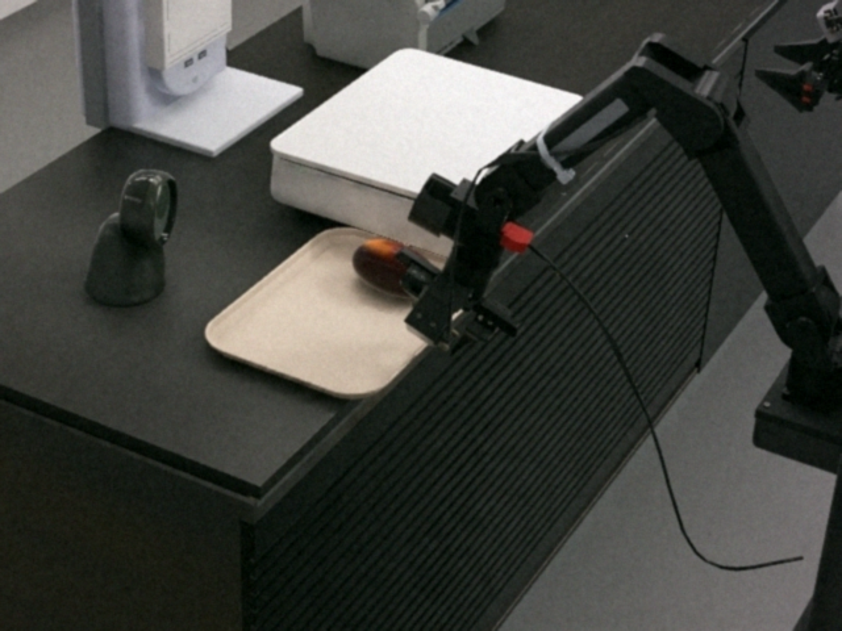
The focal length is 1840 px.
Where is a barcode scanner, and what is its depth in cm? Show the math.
Location: (120, 268)
Endpoints: (121, 307), (142, 169)
Apparent size = √((142 - 121)² + (307 - 169)²) = 140 px
True size ≈ 17.3 cm
Depth = focal length × true size / apparent size = 1840 × 17.3 / 140 = 227.4 cm
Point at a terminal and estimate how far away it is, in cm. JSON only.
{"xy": [151, 75], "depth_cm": 264.7}
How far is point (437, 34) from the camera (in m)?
2.859
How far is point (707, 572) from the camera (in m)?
3.292
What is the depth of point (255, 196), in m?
2.531
